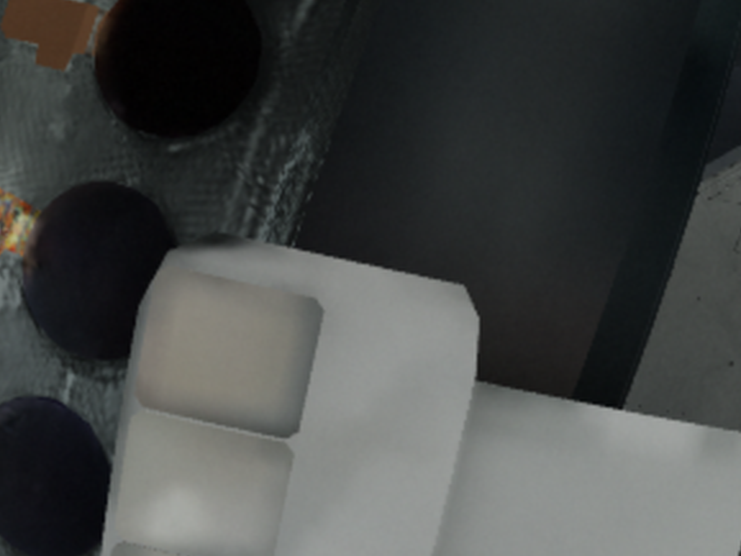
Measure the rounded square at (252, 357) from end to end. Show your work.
Physical size ≈ 3.2 cm
Edge pixels: (144, 334), (312, 370)
Apparent size = sqrt((312 - 144)^2 + (370 - 334)^2) = 172 px
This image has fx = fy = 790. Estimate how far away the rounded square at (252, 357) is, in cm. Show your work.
Distance from the camera = focal length * physical size / apparent size = 790 * 3.2 / 172 = 14.7 cm
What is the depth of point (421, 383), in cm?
14.6
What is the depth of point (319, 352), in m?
0.144
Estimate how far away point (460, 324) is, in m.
0.148
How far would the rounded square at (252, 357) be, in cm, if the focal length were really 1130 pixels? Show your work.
Distance from the camera = focal length * physical size / apparent size = 1130 * 3.2 / 172 = 21.0 cm
